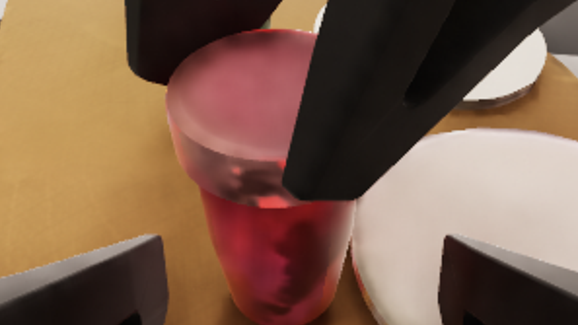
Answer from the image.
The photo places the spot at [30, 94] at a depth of 0.158 m.
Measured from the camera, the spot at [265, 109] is 0.069 m away.
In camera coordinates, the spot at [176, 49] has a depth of 0.077 m.
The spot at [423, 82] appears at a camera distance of 0.061 m.
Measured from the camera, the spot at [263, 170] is 0.063 m away.
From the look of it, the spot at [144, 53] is 0.073 m from the camera.
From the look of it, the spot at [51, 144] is 0.143 m from the camera.
